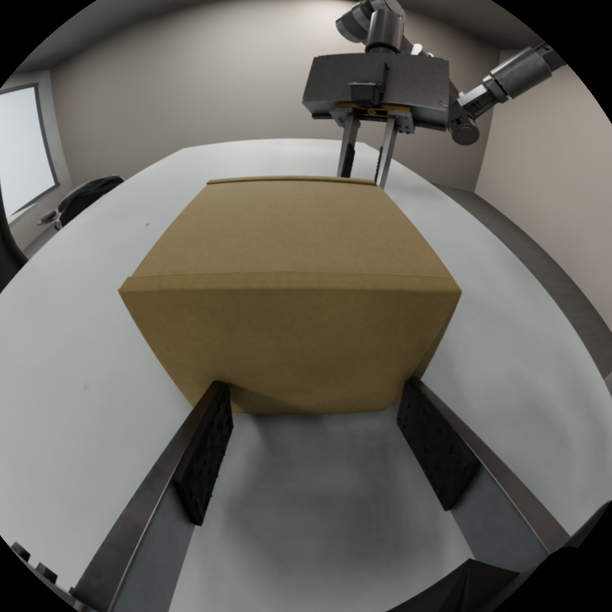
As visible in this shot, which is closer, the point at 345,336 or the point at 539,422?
the point at 345,336

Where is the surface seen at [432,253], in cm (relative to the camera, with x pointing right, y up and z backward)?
(4.5, 1.9, -8.1)

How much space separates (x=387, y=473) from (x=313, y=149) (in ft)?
2.582

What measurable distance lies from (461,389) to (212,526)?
152 millimetres

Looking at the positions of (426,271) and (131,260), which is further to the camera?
(131,260)

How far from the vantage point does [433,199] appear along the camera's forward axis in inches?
14.93

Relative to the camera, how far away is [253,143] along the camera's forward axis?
76.6 cm

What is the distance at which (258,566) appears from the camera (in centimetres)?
6.4

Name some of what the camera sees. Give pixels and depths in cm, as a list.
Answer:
- brown cardboard box [300,304]: 6.6 cm

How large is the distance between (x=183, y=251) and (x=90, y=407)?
0.124m

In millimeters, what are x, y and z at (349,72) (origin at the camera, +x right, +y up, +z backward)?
(53, 268, -202)

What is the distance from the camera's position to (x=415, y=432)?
8.1 cm

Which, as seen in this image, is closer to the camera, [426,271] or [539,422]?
[426,271]

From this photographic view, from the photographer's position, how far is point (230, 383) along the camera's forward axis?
3.72 inches

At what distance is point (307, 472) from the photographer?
98 mm

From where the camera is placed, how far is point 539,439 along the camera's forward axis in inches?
3.84

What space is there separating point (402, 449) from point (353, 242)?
0.328 ft

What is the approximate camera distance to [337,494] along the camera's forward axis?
91mm
